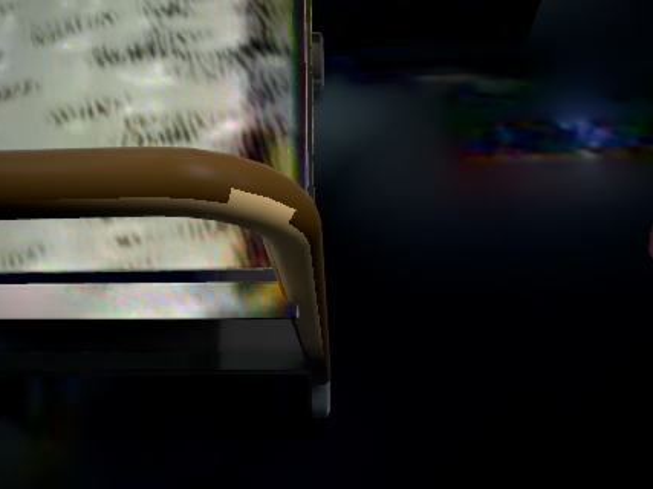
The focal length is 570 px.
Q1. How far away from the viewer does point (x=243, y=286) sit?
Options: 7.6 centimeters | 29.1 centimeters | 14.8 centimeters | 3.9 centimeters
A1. 29.1 centimeters

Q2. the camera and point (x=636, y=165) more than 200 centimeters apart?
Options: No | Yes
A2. No

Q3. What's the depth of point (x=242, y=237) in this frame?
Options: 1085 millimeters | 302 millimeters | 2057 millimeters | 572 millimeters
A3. 302 millimeters

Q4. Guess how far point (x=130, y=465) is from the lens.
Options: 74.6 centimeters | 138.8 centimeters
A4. 74.6 centimeters

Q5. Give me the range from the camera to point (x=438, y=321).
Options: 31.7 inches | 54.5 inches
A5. 31.7 inches

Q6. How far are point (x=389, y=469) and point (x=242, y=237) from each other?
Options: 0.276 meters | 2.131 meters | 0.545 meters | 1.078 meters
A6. 0.545 meters

